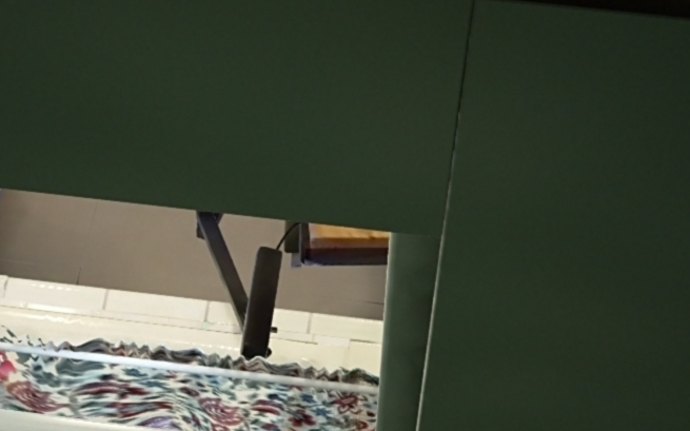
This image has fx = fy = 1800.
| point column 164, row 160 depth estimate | 4.0 ft |
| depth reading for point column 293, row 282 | 12.7 ft |
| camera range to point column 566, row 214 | 4.0 ft |
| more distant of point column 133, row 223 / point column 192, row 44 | point column 133, row 223 |
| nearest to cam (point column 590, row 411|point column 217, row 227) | point column 590, row 411 |
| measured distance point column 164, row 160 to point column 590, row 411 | 1.4 ft |
